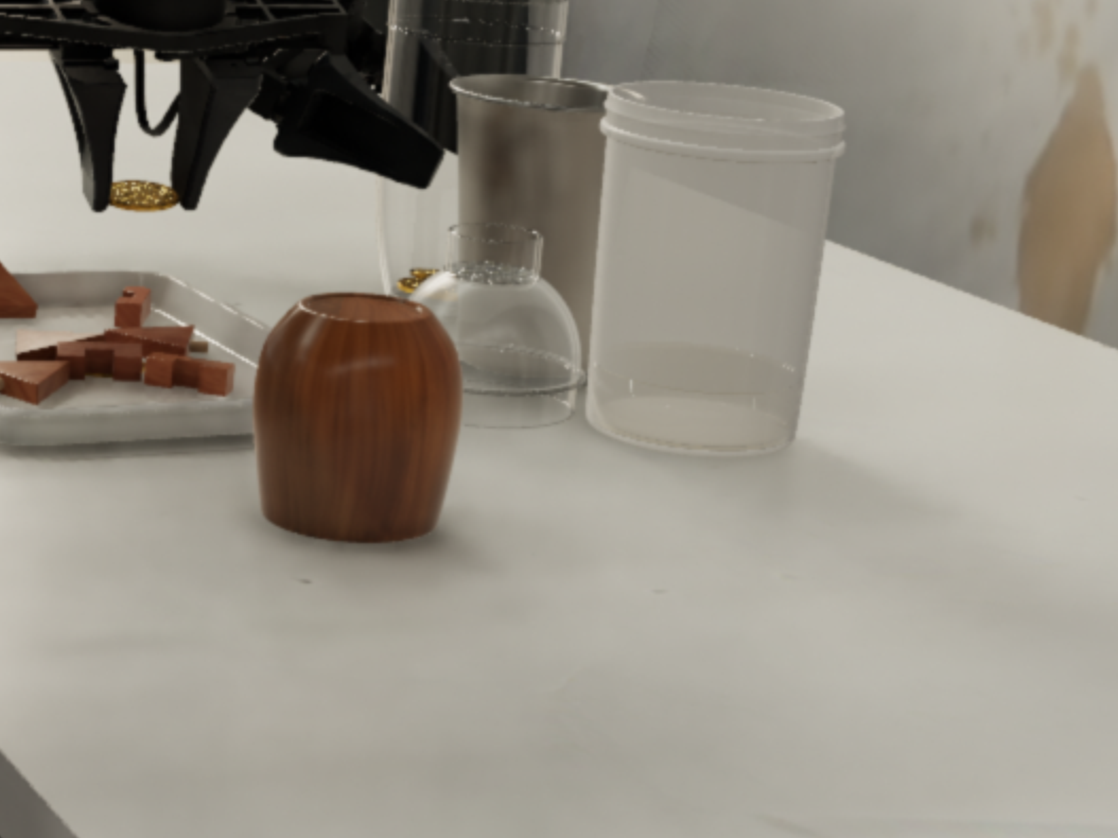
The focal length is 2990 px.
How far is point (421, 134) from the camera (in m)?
1.402
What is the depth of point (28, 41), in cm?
125.8
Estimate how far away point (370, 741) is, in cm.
88.3
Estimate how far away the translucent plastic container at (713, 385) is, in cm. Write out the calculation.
Real size ≈ 9.1 cm
Opposite edges: (596, 260), (818, 280)
Apparent size = √((818 - 596)² + (280 - 260)²) = 223 px
Depth = focal length × real size / apparent size = 2990 × 9.1 / 223 = 122.0 cm
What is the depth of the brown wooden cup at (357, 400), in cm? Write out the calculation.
Real size ≈ 9.4 cm
Opposite edges: (357, 292), (357, 542)
Apparent size = 542 - 292 = 250 px
Depth = focal length × real size / apparent size = 2990 × 9.4 / 250 = 112.4 cm
